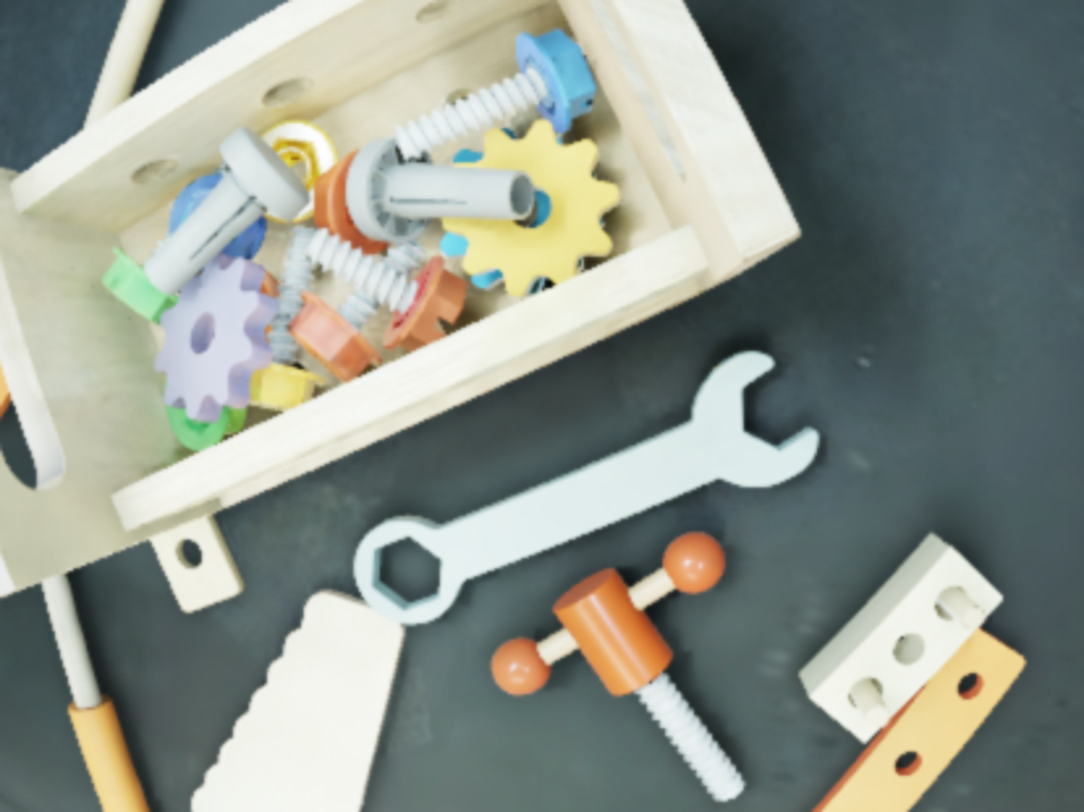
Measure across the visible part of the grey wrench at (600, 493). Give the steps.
True span ≈ 14.1 cm
Opposite edges: (369, 604), (743, 425)
Apparent span = sqrt((743 - 369)^2 + (604 - 425)^2) = 415 px
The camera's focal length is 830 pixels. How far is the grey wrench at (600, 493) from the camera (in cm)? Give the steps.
Distance = focal length * true span / apparent span = 830 * 14.1 / 415 = 28.2 cm
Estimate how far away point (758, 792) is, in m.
0.265
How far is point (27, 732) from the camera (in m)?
0.308
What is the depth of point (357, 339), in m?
0.244
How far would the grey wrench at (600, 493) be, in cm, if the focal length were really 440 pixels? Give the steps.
Distance = focal length * true span / apparent span = 440 * 14.1 / 415 = 14.9 cm
